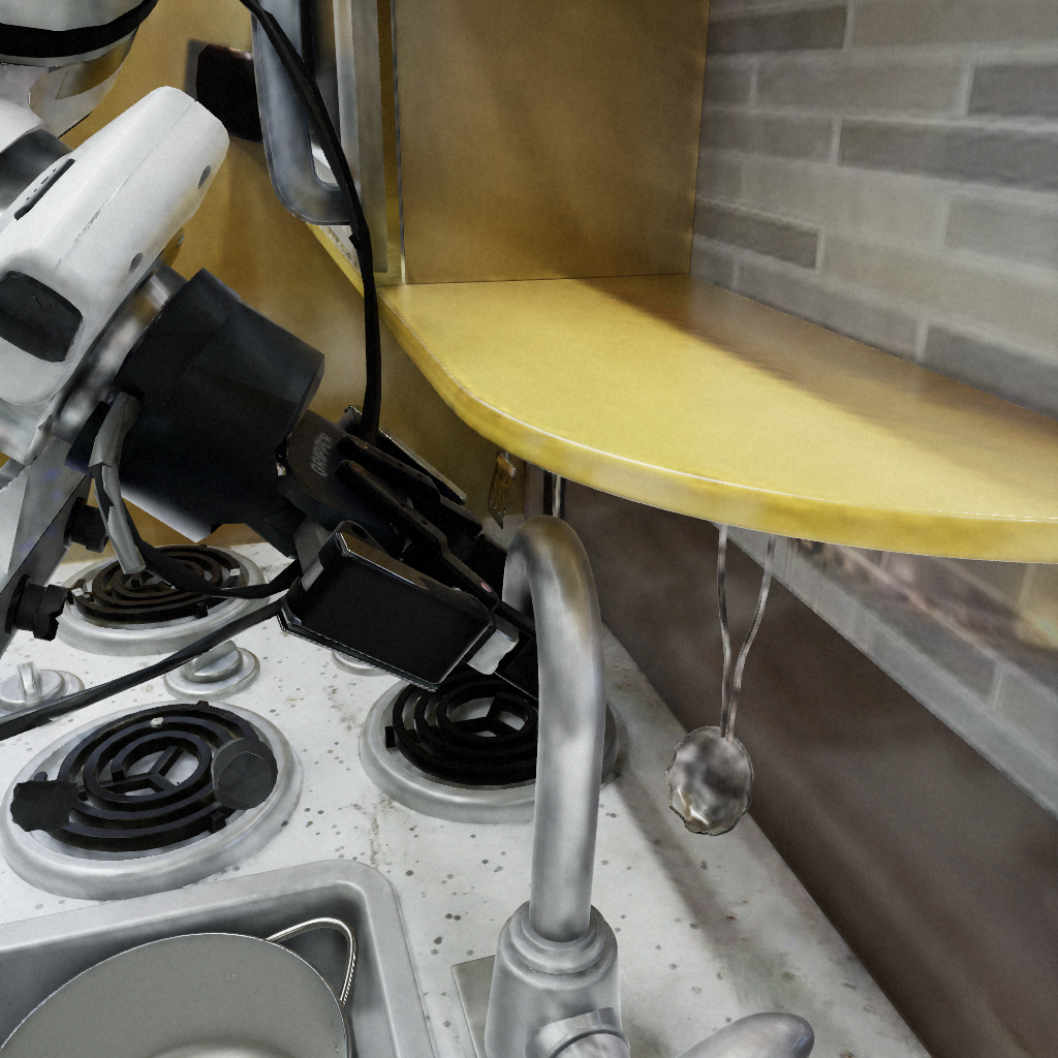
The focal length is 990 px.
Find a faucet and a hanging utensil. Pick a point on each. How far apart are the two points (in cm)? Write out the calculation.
Faucet: at (539, 591), depth ~ 28.6 cm
Hanging utensil: at (716, 775), depth ~ 37.8 cm
Offset in the image plane ~ 10.2 cm
Depth offset = 37.8 - 28.6 = 9.2 cm
Total distance = sqrt(offset in the image plane**2 + depth offset**2) = sqrt(10.2**2 + 9.2**2) = 13.7 cm
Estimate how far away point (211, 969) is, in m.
0.412
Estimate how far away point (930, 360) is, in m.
0.280
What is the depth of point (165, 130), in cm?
24.0
